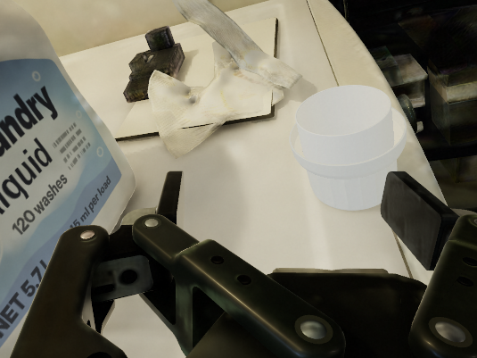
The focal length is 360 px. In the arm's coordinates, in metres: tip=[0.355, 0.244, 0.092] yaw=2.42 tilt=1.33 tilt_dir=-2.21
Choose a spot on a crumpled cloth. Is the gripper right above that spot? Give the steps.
Crumpled cloth: pixel (168, 95)
Where the gripper would land: (304, 285)
Gap right in the image ≈ -0.099 m
Gap up in the image ≈ 0.249 m
Image right, in the arm's axes = (cos(yaw), sin(yaw)) = (cos(2.42), sin(2.42)) = (-0.751, 0.661)
Image up, in the arm's axes = (-sin(yaw), cos(yaw)) = (-0.661, -0.751)
Move = gap right × image right + gap up × image up = -0.099 × (-0.751, 0.661) + 0.249 × (-0.661, -0.751) = (-0.090, -0.252) m
New position = tip + move = (0.355, 0.244) + (-0.090, -0.252) = (0.265, -0.008) m
Distance to move = √((-0.090)² + (-0.252)²) = 0.268 m
Lined up (within 0.02 m)? 0.268 ≥ 0.02, so no
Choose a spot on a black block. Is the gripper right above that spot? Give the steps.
Black block: pixel (174, 56)
Where the gripper would land: (304, 285)
Gap right in the image ≈ -0.099 m
Gap up in the image ≈ 0.362 m
Image right, in the arm's axes = (cos(yaw), sin(yaw)) = (cos(2.42), sin(2.42)) = (-0.751, 0.661)
Image up, in the arm's axes = (-sin(yaw), cos(yaw)) = (-0.661, -0.751)
Move = gap right × image right + gap up × image up = -0.099 × (-0.751, 0.661) + 0.362 × (-0.661, -0.751) = (-0.165, -0.337) m
New position = tip + move = (0.355, 0.244) + (-0.165, -0.337) = (0.190, -0.093) m
Distance to move = √((-0.165)² + (-0.337)²) = 0.375 m
Lined up (within 0.02 m)? 0.375 ≥ 0.02, so no
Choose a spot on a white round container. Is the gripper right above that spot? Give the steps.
White round container: pixel (348, 154)
Where the gripper would land: (304, 285)
Gap right in the image ≈ 0.043 m
Gap up in the image ≈ 0.048 m
Image right, in the arm's axes = (cos(yaw), sin(yaw)) = (cos(2.42), sin(2.42)) = (-0.751, 0.661)
Image up, in the arm's axes = (-sin(yaw), cos(yaw)) = (-0.661, -0.751)
Move = gap right × image right + gap up × image up = 0.043 × (-0.751, 0.661) + 0.048 × (-0.661, -0.751) = (-0.064, -0.008) m
New position = tip + move = (0.355, 0.244) + (-0.064, -0.008) = (0.291, 0.236) m
Distance to move = √((-0.064)² + (-0.008)²) = 0.064 m
Lined up (within 0.02 m)? 0.064 ≥ 0.02, so no
